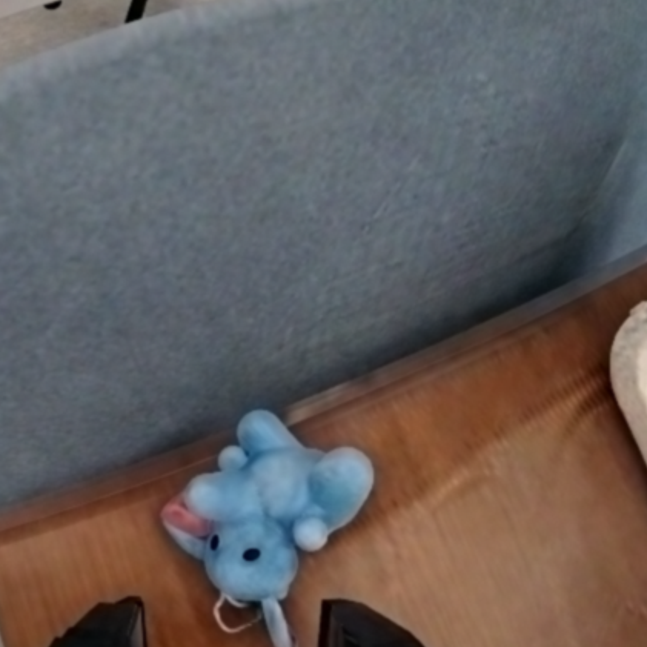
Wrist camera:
The camera is separated from the blue elephant @ (306, 494) by eighteen centimetres.
By my estimate, the spot at (122, 446) is twenty-three centimetres from the camera.
Relative to the camera, the spot at (275, 455) sits at a depth of nineteen centimetres.
